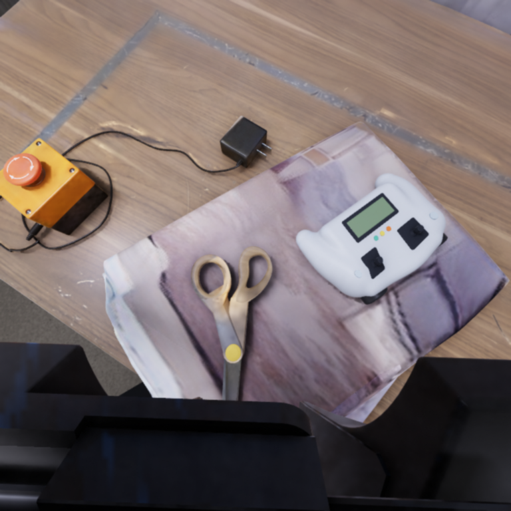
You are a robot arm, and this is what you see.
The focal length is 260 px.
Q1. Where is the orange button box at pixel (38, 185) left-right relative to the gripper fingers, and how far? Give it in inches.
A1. 9.6 inches left

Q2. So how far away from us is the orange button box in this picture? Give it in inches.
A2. 11.4 inches

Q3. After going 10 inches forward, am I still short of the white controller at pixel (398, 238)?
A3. No

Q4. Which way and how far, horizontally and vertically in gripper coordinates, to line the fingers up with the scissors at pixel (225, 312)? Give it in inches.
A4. 1.2 inches left, then 0.9 inches down

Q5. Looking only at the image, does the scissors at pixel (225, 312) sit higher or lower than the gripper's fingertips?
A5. Higher

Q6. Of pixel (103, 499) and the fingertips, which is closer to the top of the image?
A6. The fingertips

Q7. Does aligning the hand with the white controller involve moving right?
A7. Yes

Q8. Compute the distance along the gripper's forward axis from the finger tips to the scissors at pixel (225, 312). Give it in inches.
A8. 5.1 inches

